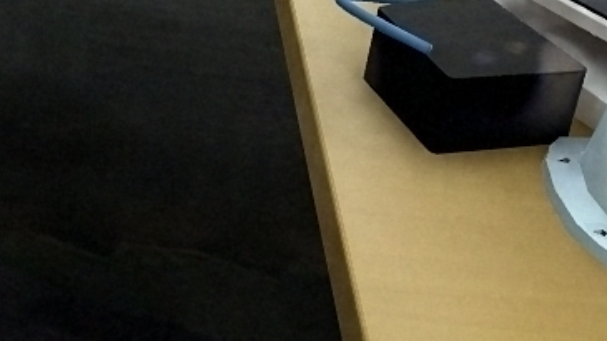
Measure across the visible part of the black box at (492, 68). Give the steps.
True span ~ 13.2 cm
Opposite edges: (364, 80), (580, 61)
Span in pixels = sqrt((580 - 364)**2 + (80 - 61)**2) = 217 px
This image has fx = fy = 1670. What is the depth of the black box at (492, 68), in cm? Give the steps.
Depth = focal length * true span / span in pixels = 1670 * 13.2 / 217 = 101.6 cm
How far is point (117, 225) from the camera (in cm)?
211.6
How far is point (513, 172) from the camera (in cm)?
96.7
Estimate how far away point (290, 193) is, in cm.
225.2
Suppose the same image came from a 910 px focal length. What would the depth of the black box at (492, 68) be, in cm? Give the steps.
Depth = focal length * true span / span in pixels = 910 * 13.2 / 217 = 55.4 cm
